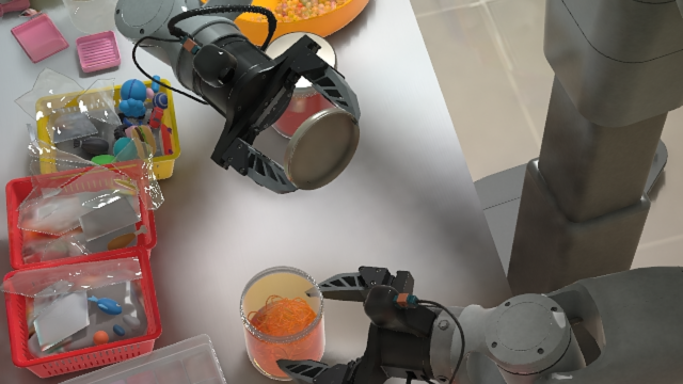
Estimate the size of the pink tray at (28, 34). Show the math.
Actual span ≈ 5.1 cm
Edges: (23, 49), (56, 26)
Span in the image = √((56 - 23)² + (49 - 26)²) = 40 px
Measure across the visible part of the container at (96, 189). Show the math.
Actual span ≈ 14.4 cm
Edges: (21, 202), (156, 180)
Span in the image = √((156 - 21)² + (202 - 180)²) = 137 px
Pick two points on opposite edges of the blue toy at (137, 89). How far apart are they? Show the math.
Actual span ≈ 4.2 cm
Edges: (120, 88), (157, 92)
Span in the image = √((157 - 120)² + (92 - 88)²) = 37 px
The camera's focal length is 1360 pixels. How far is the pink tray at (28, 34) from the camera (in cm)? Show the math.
Depth = focal length · actual span / span in the image = 1360 · 5.1 / 40 = 173.4 cm
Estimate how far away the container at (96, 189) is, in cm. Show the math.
Depth = focal length · actual span / span in the image = 1360 · 14.4 / 137 = 142.9 cm
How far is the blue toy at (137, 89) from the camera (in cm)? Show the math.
Depth = focal length · actual span / span in the image = 1360 · 4.2 / 37 = 154.4 cm
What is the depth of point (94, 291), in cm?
141.1
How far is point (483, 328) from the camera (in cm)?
123.5
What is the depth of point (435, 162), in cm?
155.6
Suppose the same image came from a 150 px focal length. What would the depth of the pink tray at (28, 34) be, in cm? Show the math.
Depth = focal length · actual span / span in the image = 150 · 5.1 / 40 = 19.1 cm
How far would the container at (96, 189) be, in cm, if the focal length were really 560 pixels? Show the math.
Depth = focal length · actual span / span in the image = 560 · 14.4 / 137 = 58.9 cm
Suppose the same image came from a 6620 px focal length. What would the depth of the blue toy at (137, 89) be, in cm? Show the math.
Depth = focal length · actual span / span in the image = 6620 · 4.2 / 37 = 751.5 cm
